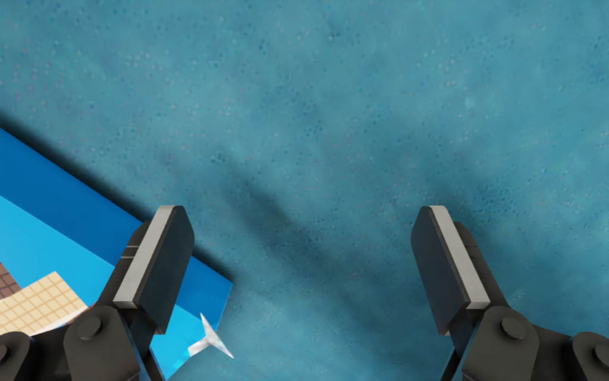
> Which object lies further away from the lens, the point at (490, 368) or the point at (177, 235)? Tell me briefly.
The point at (177, 235), I'd say.
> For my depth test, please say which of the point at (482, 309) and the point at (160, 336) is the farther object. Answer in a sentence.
I'd go with the point at (160, 336).
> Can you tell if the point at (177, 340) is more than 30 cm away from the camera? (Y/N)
N
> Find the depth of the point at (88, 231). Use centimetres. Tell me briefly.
12.9 cm, roughly.
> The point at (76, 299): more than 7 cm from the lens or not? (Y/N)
Y
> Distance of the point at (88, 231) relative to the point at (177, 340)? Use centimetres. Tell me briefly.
Just about 6.2 cm.
